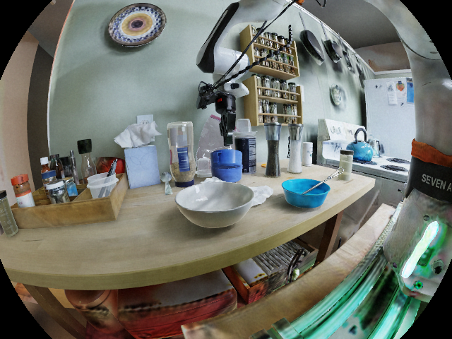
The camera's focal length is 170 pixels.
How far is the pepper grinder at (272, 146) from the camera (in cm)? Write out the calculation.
True span ≈ 18.8 cm
Edge pixels: (272, 122), (272, 177)
Span in pixels = 177 − 122 = 55 px
Distance = focal length × true span / span in pixels = 170 × 18.8 / 55 = 58.1 cm
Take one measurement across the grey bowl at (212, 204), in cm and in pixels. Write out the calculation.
True span ≈ 11.9 cm
Edge pixels: (176, 205), (252, 205)
Span in pixels = 252 − 176 = 76 px
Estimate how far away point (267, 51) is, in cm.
68.1
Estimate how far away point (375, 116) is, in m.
1.143
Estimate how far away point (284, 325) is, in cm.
9.7
